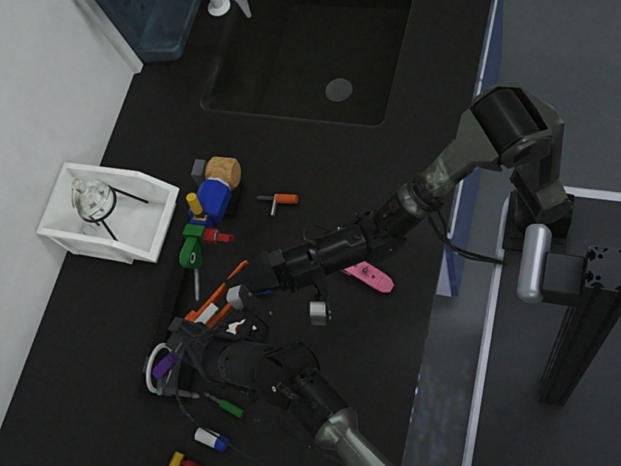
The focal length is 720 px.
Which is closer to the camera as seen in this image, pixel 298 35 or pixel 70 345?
pixel 70 345

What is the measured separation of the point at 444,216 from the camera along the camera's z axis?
130.9 cm

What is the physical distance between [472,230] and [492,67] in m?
0.464

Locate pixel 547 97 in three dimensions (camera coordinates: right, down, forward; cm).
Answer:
(72.2, -41.2, 218.4)

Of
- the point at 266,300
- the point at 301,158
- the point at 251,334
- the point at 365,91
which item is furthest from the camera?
the point at 365,91

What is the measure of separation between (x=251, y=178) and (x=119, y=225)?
11.29 inches

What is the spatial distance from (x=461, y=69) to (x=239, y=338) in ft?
2.557

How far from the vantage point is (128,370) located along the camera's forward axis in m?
1.335

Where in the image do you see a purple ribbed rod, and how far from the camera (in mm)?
(163, 366), 1016 mm

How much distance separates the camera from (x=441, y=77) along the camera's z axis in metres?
1.422

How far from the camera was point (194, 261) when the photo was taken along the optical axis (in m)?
1.207

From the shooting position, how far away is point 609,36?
221.6cm

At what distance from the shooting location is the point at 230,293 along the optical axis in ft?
3.130

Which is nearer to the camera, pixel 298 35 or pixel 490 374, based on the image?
pixel 490 374

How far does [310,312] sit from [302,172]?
471mm

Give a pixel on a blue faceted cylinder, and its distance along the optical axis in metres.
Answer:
[211, 204], 1.231 metres

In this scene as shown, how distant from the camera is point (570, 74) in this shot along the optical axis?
2.195 meters

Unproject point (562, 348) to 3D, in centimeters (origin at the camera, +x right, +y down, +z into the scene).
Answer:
(29.1, 13.3, 82.7)

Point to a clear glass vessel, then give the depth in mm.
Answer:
(90, 196), 1301 mm

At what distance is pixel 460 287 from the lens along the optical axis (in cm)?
202.2
